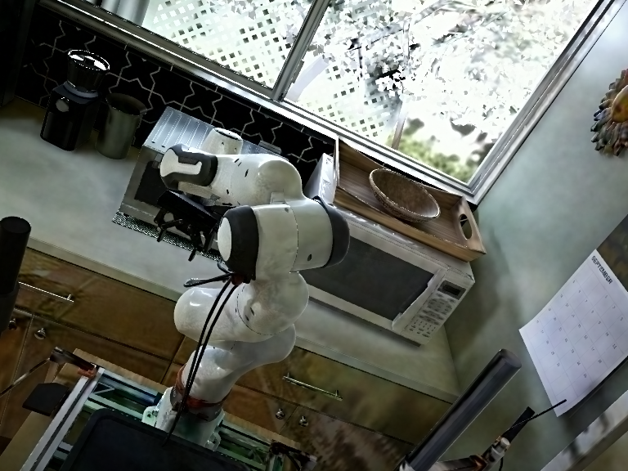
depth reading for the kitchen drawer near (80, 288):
1.60m
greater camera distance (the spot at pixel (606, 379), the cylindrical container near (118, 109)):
the cylindrical container near (118, 109)
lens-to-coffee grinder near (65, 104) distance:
1.77m
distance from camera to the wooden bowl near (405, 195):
1.94m
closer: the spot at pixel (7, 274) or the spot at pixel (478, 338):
the spot at pixel (7, 274)
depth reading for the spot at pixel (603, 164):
1.60m
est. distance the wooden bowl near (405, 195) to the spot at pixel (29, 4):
1.28m
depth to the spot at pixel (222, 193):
1.10m
